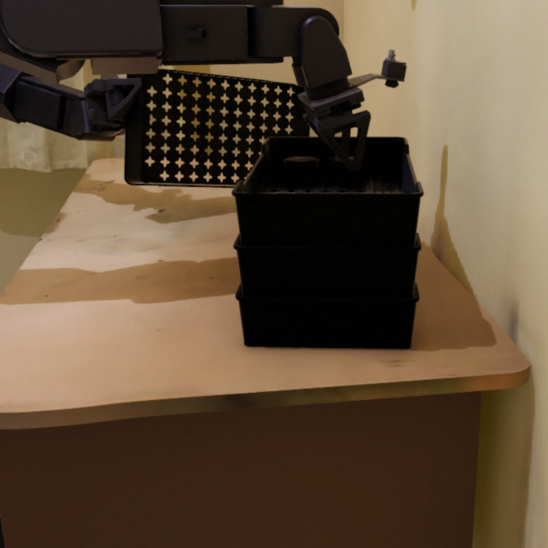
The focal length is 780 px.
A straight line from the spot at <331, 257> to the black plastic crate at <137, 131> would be fifty-eight centimetres long.
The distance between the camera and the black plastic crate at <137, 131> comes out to one hundred twenty-six centimetres.
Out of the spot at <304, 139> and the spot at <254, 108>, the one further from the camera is the spot at <254, 108>.
